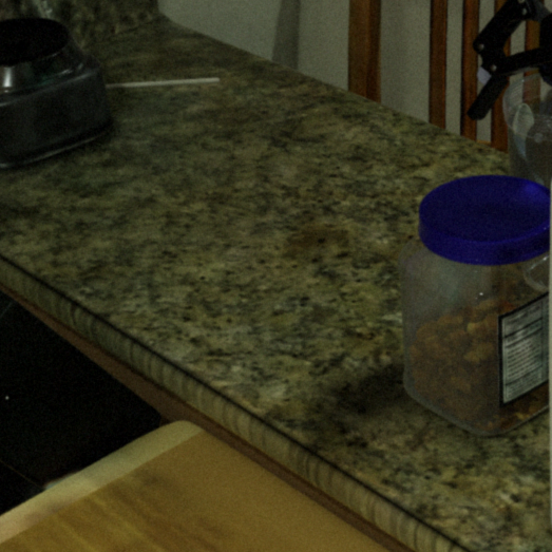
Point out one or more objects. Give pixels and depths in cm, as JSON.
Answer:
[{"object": "dark grey appliance", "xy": [19, 71], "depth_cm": 180.4}]

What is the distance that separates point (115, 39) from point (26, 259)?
0.556 meters

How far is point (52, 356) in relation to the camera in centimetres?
143.5

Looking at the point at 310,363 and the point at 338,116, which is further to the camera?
the point at 338,116

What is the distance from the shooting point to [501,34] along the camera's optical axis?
4.177 feet

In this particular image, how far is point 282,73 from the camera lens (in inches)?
78.74

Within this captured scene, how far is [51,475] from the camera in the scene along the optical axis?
148.3cm

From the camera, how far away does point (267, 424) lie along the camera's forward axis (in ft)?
4.558

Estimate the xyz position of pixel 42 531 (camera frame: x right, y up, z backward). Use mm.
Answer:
(-198, -216, -1431)

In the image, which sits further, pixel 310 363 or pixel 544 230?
pixel 310 363

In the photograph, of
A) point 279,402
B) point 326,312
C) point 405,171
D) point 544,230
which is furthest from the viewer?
point 405,171

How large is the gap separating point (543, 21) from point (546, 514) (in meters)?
0.368

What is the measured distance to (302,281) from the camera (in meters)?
1.579

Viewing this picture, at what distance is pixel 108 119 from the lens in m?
1.882

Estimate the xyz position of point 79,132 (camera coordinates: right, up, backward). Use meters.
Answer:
(-0.218, 0.160, -1.857)

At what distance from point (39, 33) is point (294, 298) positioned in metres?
0.529

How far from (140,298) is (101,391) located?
124mm

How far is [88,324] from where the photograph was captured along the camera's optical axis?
1.563 m
